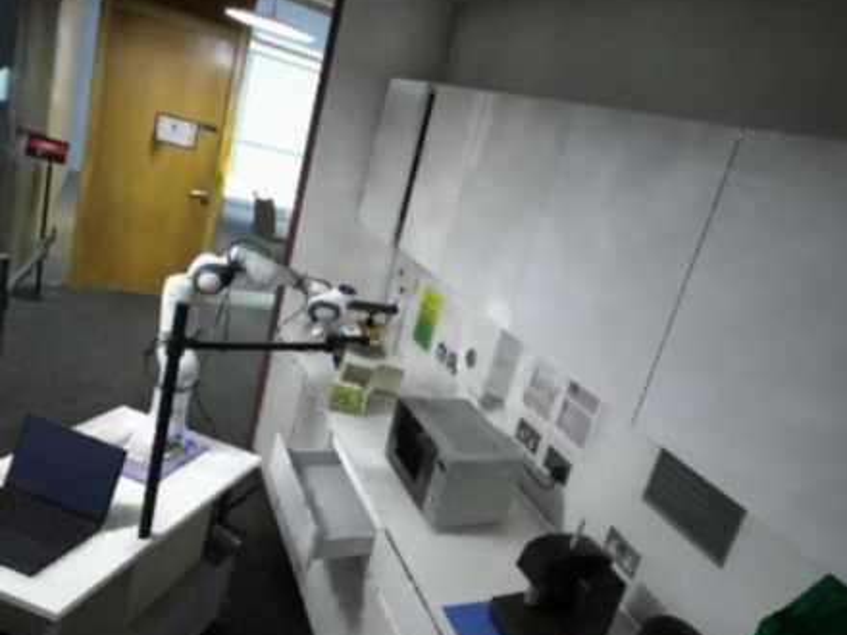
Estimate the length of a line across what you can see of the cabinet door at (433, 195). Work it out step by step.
Physical size: about 72.1 cm
Edge pixels: (416, 261), (462, 88)
Size in pixels = sqrt((462 - 416)^2 + (261 - 88)^2) = 179 px
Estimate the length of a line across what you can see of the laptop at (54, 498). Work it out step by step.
Physical size: about 40.3 cm
Edge pixels: (27, 577), (78, 431)
Size in pixels = sqrt((78 - 27)^2 + (577 - 431)^2) = 155 px
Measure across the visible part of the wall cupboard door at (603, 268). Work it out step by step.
Physical size: about 71.7 cm
Edge pixels: (564, 374), (660, 117)
Size in pixels = sqrt((660 - 564)^2 + (374 - 117)^2) = 274 px
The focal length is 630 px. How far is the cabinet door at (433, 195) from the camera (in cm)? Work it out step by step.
Depth = focal length * physical size / size in pixels = 630 * 72.1 / 179 = 253.8 cm
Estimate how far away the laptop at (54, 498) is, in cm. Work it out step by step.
Depth = focal length * physical size / size in pixels = 630 * 40.3 / 155 = 163.8 cm
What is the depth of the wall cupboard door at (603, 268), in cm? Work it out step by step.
Depth = focal length * physical size / size in pixels = 630 * 71.7 / 274 = 164.9 cm
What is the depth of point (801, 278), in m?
1.22
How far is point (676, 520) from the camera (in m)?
1.76
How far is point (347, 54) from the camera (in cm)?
305.5
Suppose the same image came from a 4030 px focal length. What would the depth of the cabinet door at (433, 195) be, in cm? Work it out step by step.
Depth = focal length * physical size / size in pixels = 4030 * 72.1 / 179 = 1623.3 cm
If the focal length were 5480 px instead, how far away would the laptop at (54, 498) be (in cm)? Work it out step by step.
Depth = focal length * physical size / size in pixels = 5480 * 40.3 / 155 = 1424.8 cm
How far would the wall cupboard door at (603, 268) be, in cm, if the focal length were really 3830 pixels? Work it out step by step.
Depth = focal length * physical size / size in pixels = 3830 * 71.7 / 274 = 1002.2 cm
